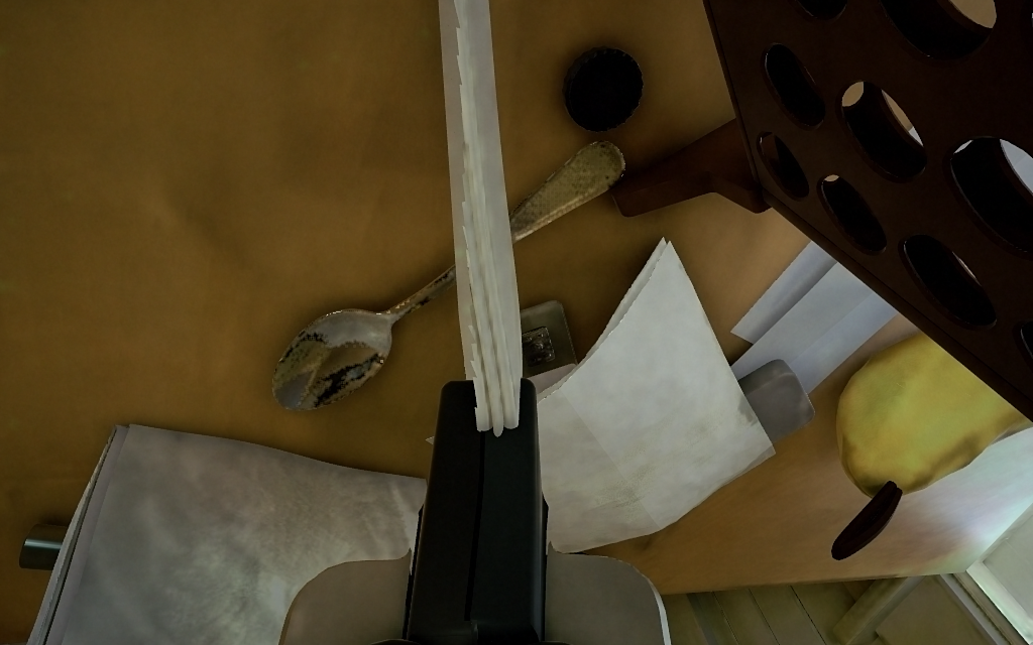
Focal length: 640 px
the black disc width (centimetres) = 3.1
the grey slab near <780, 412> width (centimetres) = 3.0
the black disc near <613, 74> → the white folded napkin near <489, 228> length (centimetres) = 20.9
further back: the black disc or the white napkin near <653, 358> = white napkin
